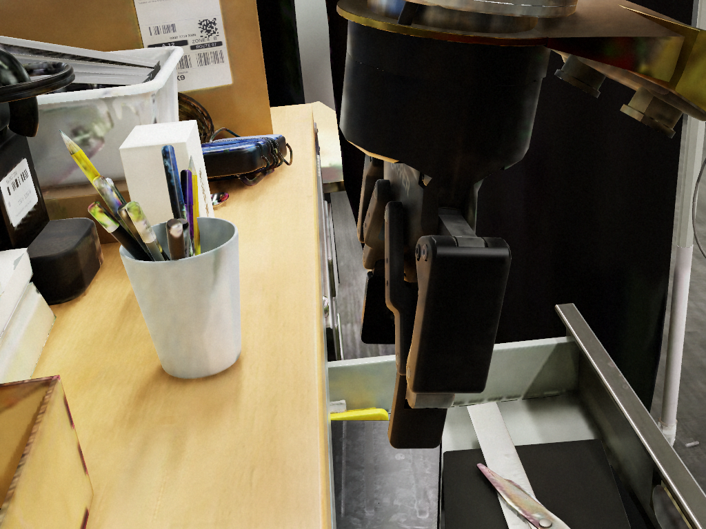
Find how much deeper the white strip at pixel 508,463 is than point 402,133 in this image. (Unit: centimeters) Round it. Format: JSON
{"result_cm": 32}
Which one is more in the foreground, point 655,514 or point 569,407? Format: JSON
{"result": "point 655,514"}
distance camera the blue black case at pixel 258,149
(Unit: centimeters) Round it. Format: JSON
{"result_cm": 86}
